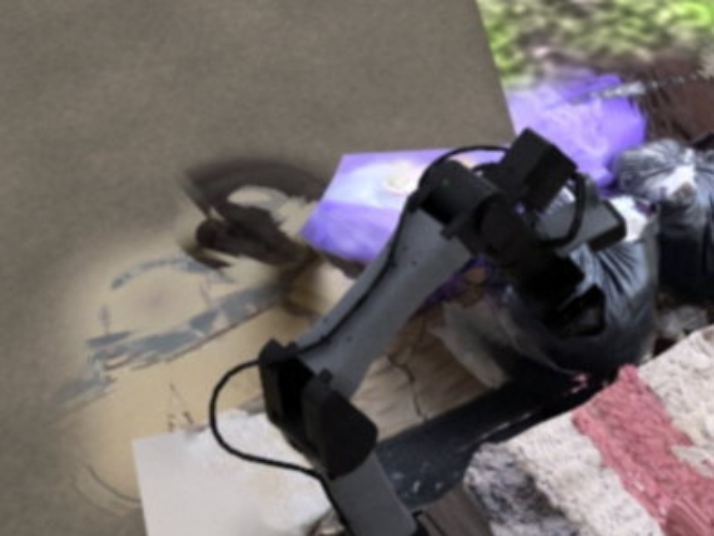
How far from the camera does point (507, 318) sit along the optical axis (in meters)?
2.265

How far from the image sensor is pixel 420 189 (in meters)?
1.696

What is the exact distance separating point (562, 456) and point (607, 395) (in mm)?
108

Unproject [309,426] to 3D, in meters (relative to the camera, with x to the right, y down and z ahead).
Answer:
(-0.043, 0.146, 1.677)

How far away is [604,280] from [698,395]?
0.617 ft

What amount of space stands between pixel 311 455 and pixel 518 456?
480 mm

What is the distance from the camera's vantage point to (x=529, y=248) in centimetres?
176.5

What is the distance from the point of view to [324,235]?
2.316m

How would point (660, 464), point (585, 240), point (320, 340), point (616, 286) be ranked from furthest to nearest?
point (616, 286), point (660, 464), point (585, 240), point (320, 340)

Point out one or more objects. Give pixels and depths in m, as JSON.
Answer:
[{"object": "striped rag mat", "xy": [667, 460], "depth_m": 2.100}]

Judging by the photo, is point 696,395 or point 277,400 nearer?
point 277,400

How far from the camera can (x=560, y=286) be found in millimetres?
1795

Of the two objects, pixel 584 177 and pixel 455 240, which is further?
pixel 584 177

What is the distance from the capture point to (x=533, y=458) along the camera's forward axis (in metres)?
2.126

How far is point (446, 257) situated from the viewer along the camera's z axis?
5.491 ft

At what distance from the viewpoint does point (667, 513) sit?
6.723 ft

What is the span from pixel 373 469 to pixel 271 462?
104 mm

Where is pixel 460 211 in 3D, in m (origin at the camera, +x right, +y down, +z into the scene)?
(0.096, -0.052, 1.668)
